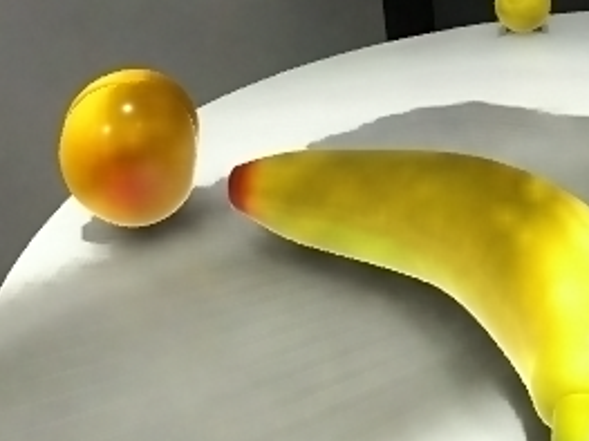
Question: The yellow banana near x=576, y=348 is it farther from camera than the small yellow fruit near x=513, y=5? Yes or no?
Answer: no

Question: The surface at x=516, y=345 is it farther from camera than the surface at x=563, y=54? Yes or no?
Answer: no

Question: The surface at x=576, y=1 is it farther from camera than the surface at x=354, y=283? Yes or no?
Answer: yes

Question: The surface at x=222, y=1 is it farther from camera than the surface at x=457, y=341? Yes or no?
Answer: yes

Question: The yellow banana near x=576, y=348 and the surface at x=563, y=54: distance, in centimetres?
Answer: 44.0 cm

